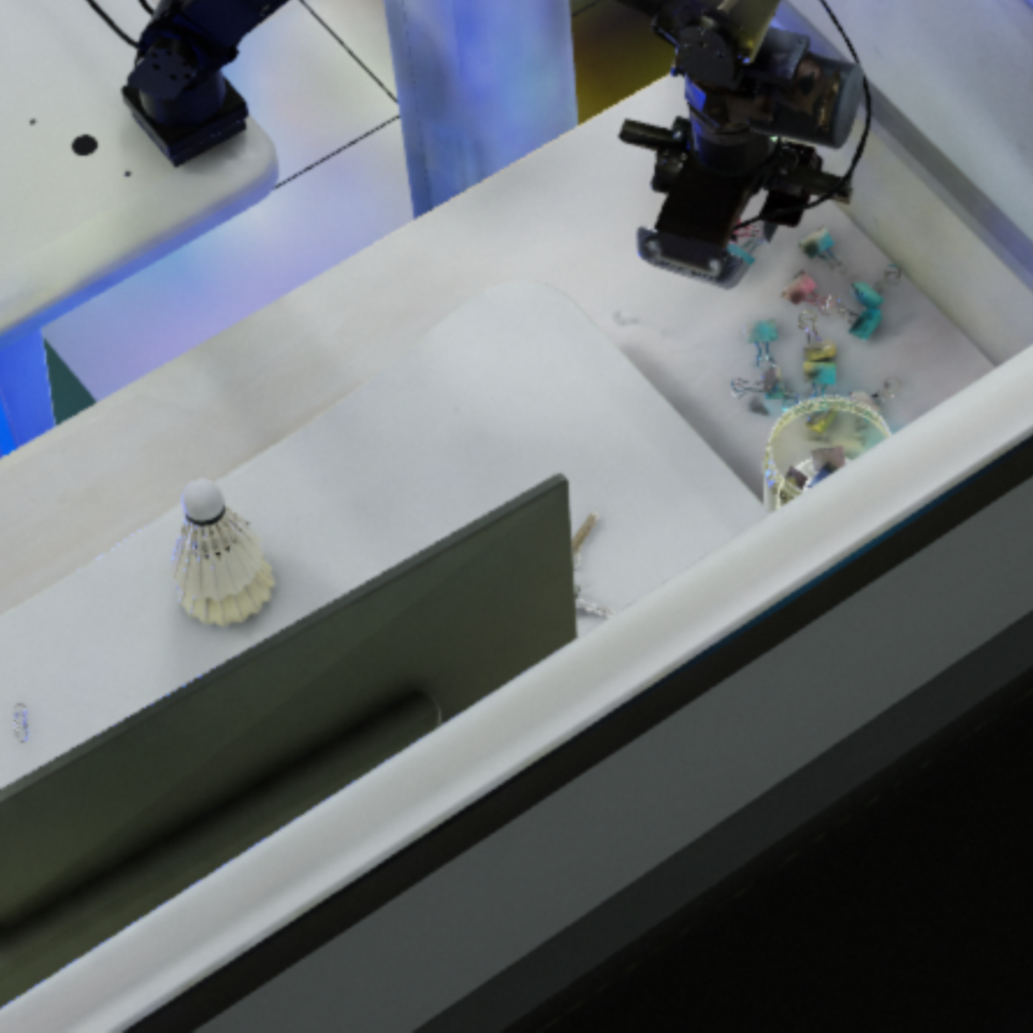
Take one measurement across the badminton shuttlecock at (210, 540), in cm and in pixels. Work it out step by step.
True size ≈ 5.7 cm
Opposite edges: (179, 536), (262, 549)
Size in pixels = √((262 − 179)² + (549 − 536)²) = 84 px
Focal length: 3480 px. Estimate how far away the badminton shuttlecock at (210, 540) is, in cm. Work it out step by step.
Distance = focal length × true size ÷ size in pixels = 3480 × 5.7 ÷ 84 = 236.1 cm
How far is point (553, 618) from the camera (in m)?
1.975
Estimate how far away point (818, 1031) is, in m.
2.337
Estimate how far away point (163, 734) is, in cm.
180.0
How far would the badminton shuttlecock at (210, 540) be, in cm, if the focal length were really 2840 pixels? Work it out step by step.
Distance = focal length × true size ÷ size in pixels = 2840 × 5.7 ÷ 84 = 192.7 cm
